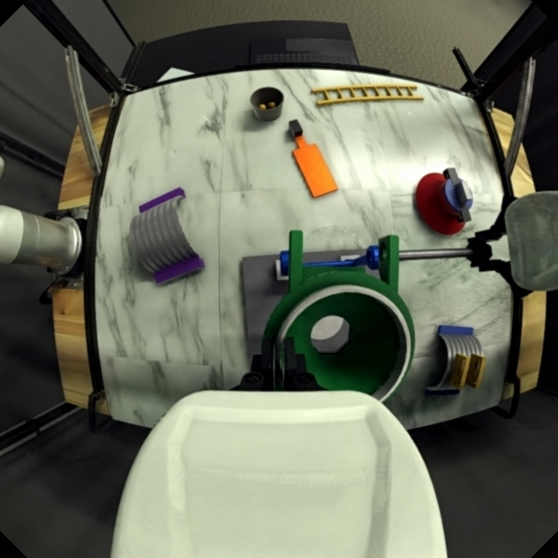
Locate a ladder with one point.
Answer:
(391, 96)

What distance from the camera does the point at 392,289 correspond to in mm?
185

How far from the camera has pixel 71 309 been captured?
442 mm

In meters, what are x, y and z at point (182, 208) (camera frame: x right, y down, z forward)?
(-0.176, -0.129, 0.436)

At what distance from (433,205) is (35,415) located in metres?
1.188

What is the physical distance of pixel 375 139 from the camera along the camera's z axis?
427 mm

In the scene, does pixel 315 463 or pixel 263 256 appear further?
pixel 263 256

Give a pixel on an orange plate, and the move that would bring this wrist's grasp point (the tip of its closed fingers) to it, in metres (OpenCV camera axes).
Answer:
(314, 176), offset (0.062, -0.231, 0.241)

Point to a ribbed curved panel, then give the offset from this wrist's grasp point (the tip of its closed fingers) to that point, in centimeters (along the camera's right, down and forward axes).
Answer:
[156, 235], offset (-18.9, -12.2, 18.4)

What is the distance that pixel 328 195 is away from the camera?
1.402ft

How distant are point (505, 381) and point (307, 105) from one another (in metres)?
0.745

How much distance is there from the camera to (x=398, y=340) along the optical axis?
0.618ft

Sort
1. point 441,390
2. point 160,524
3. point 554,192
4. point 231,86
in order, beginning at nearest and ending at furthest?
point 160,524 < point 554,192 < point 441,390 < point 231,86

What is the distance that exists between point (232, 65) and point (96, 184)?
0.614 m

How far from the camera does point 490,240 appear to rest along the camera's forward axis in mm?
254

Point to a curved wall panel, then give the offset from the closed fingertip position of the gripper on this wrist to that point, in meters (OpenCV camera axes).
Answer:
(459, 374), offset (0.303, 0.106, 0.158)

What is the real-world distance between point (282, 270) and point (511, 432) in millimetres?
785

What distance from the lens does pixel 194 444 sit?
7.7 cm

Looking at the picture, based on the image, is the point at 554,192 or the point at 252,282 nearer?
the point at 554,192

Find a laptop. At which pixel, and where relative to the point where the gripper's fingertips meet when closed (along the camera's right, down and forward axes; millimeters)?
[289, 48], offset (36, -838, 452)

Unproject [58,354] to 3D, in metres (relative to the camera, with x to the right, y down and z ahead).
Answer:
(-0.527, 0.180, 0.442)

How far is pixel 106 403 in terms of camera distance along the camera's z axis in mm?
435

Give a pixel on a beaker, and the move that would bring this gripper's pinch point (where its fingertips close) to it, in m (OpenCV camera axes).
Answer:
(268, 115), offset (-0.019, -0.353, 0.226)
